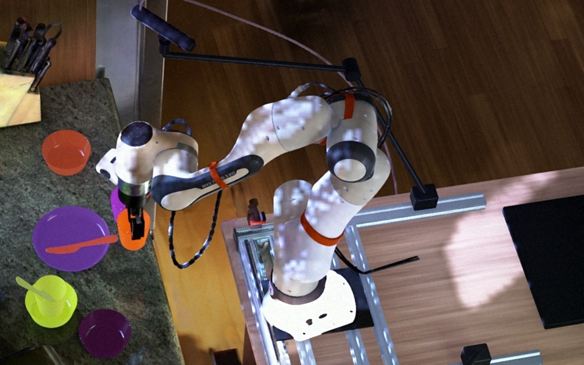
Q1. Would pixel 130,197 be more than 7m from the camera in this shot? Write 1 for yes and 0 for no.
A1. 0

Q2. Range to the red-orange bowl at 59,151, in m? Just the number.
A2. 4.79

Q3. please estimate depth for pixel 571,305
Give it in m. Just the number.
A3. 4.77

